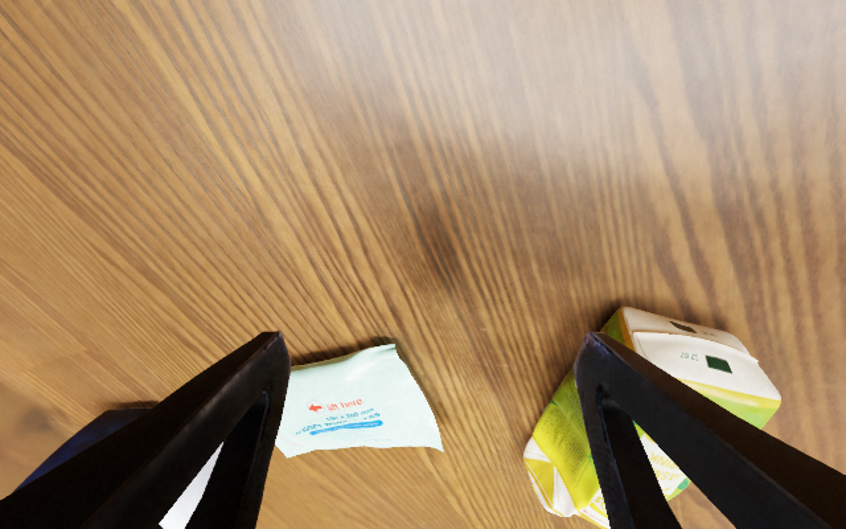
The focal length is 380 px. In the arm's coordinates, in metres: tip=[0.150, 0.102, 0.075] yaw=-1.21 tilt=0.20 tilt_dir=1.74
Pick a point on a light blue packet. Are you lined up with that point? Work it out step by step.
Light blue packet: at (339, 405)
Spot straight below the gripper: (465, 214)
Error right in the picture ≈ -0.060 m
Error up in the picture ≈ -0.112 m
Picture right, in the arm's axes = (cos(yaw), sin(yaw)) = (cos(-1.21), sin(-1.21)) = (0.353, -0.936)
Picture up, in the arm's axes = (-sin(yaw), cos(yaw)) = (0.936, 0.353)
Move = error right · picture right + error up · picture up = -0.060 · (0.353, -0.936) + (-0.112) · (0.936, 0.353) = (-0.126, 0.017) m
Target = tip + move = (0.150, 0.102) + (-0.126, 0.017) = (0.024, 0.119) m
Distance to move = √((-0.126)² + 0.017²) = 0.127 m
Lined up (within 0.02 m)? 0.127 ≥ 0.02, so no
